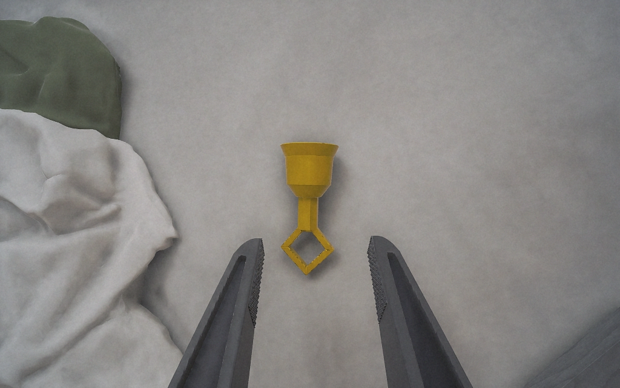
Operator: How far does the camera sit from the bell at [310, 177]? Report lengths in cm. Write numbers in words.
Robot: thirteen centimetres
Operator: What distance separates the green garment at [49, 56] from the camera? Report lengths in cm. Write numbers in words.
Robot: sixteen centimetres
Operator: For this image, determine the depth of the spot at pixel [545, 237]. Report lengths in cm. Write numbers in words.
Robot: thirteen centimetres
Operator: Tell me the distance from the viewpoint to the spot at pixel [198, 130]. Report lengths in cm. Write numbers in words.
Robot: seventeen centimetres
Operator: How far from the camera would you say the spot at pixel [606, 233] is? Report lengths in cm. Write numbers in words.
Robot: thirteen centimetres
